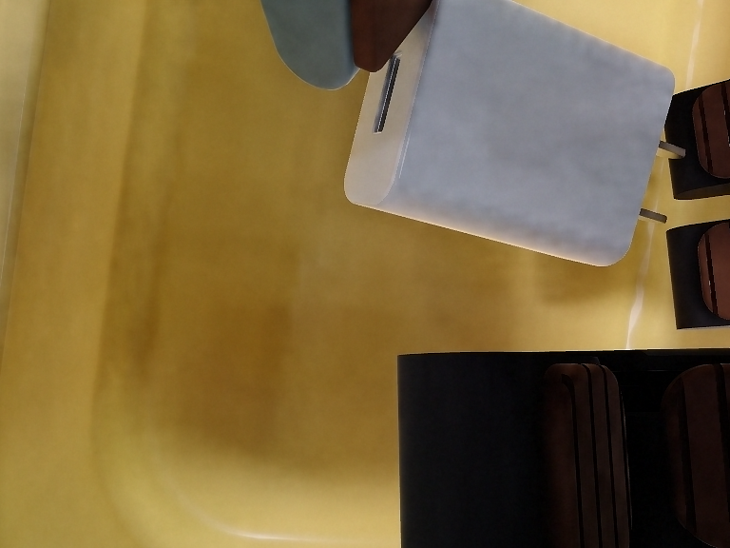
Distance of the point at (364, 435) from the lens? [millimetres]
Around 160 millimeters.

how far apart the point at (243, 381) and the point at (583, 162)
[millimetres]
Around 88 millimeters.

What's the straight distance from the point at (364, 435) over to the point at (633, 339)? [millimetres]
Around 77 millimeters.

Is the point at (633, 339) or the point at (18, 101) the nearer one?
The point at (18, 101).

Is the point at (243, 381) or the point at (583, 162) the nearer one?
The point at (583, 162).

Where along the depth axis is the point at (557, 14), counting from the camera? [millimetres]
Around 168 millimeters.

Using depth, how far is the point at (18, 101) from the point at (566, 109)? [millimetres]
Around 78 millimeters.

